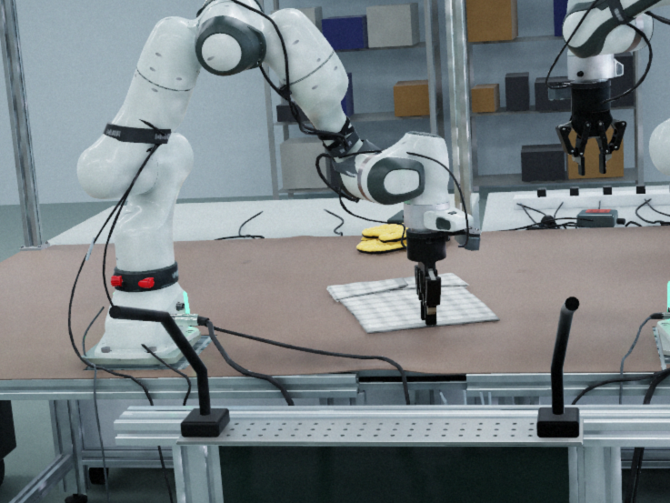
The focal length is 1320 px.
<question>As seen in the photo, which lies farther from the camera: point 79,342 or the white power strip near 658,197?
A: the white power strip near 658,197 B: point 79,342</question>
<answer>A</answer>
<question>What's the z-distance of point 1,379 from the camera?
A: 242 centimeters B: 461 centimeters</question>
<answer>A</answer>
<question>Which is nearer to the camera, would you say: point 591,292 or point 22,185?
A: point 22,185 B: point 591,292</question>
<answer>B</answer>
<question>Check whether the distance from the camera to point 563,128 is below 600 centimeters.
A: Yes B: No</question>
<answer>A</answer>
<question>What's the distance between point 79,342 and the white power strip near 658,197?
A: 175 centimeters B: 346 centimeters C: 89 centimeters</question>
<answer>A</answer>
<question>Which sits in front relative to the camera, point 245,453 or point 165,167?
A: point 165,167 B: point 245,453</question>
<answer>B</answer>
